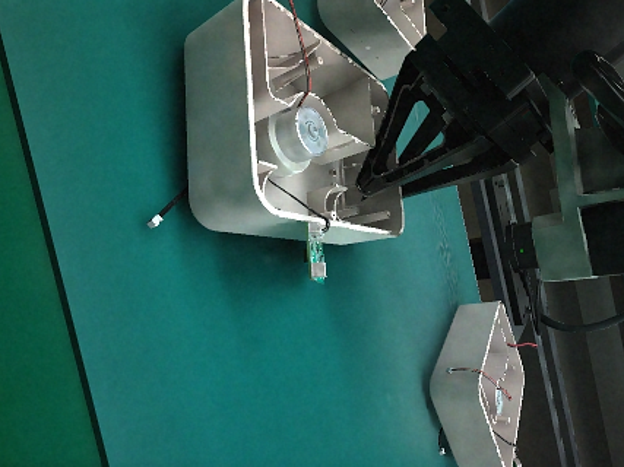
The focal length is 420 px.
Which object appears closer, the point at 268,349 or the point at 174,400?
the point at 174,400

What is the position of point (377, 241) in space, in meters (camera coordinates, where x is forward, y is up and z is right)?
(0.316, -0.006, 0.050)

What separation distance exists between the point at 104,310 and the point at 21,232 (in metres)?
0.036

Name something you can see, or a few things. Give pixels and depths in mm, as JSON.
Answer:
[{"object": "white plastic housing", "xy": [259, 136], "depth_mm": 193}]

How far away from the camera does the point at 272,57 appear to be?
21.8 centimetres

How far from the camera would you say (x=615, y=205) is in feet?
0.556

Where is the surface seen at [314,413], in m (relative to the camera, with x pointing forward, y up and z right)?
(0.229, -0.097, 0.002)

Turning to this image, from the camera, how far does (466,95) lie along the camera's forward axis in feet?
0.636

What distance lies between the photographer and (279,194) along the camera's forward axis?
8.73 inches

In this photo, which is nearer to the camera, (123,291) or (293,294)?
(123,291)

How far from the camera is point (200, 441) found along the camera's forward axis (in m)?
0.172

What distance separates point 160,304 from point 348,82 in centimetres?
16.3

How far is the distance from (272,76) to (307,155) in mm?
61

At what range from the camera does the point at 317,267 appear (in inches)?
6.65

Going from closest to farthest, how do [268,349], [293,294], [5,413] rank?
[5,413], [268,349], [293,294]

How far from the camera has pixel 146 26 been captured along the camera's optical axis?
0.605 ft

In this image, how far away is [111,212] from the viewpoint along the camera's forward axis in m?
0.159

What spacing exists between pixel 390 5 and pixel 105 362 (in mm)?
297
